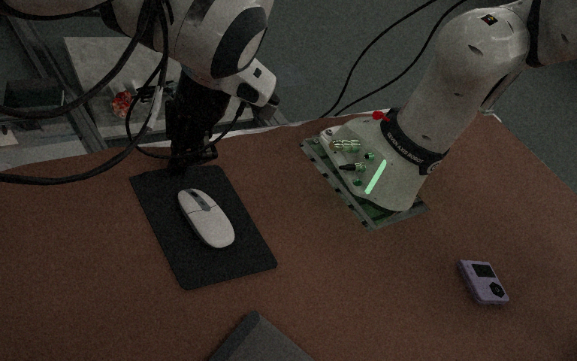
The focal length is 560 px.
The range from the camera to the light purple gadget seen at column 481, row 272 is 103 centimeters.
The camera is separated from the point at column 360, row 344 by 81 centimeters.
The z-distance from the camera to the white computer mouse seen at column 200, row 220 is 81 centimeters.
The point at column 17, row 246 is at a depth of 68 centimeters.
